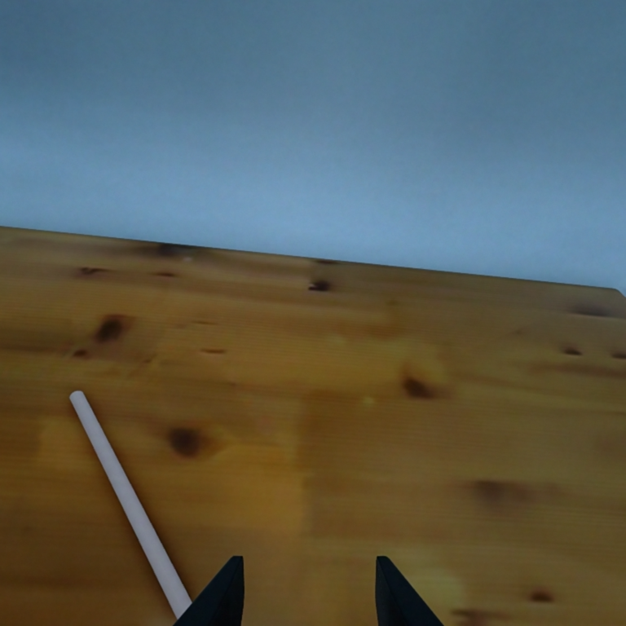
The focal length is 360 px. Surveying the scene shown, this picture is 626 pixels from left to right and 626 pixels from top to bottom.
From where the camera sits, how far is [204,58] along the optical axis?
0.867ft

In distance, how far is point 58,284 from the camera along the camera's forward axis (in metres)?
0.301

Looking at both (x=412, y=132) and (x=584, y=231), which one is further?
(x=584, y=231)

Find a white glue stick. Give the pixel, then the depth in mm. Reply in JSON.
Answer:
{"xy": [139, 520], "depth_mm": 173}

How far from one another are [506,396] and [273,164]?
0.267 metres

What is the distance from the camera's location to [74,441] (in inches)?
8.06

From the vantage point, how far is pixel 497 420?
0.812 feet

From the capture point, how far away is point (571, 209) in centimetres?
33.8

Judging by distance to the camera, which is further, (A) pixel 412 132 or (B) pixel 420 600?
(A) pixel 412 132

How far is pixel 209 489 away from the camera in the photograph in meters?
0.193

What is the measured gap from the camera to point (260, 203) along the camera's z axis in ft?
1.111

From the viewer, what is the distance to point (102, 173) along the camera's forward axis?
32.2 centimetres

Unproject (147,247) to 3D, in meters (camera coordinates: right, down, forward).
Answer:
(-0.164, -0.065, 0.356)

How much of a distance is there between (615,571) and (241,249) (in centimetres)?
35.9

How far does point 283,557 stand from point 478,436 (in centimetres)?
14.4

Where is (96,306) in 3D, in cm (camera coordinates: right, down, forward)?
(-17.4, -0.6, 28.7)

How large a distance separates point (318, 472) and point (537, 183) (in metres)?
0.311
